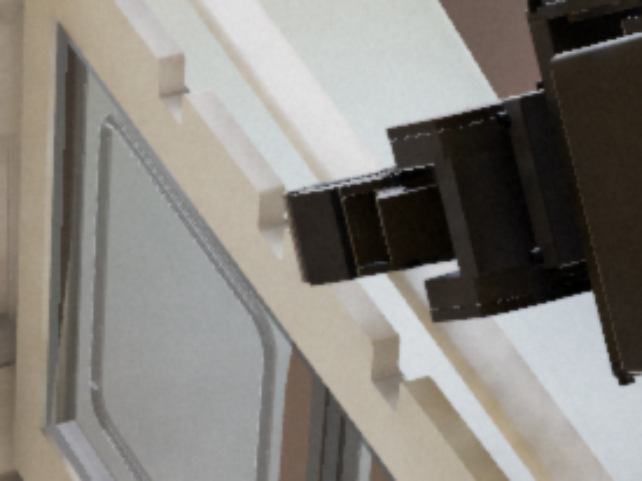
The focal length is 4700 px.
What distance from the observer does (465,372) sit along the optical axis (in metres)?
1.318

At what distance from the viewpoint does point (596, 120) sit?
3.514 feet

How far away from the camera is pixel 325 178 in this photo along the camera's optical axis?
1.378 meters

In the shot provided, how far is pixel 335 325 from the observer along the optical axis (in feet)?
4.568

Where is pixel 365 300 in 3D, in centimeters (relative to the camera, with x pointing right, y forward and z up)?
(1.3, 138.5, -1.8)

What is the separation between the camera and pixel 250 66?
141.2cm

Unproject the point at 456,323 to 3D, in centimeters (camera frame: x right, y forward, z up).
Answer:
(3.8, 132.9, -2.3)

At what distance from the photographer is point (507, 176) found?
1216 millimetres

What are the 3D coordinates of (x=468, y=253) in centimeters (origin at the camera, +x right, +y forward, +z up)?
(3.8, 122.0, -0.3)

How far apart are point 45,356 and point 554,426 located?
38.1 cm

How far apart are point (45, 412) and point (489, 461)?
1.179 ft

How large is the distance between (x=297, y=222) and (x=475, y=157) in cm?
12.0

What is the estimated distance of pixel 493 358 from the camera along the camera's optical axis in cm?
131.8

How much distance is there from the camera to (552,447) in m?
1.292

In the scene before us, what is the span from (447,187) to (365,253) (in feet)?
0.262

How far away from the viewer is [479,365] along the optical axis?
131.6 centimetres
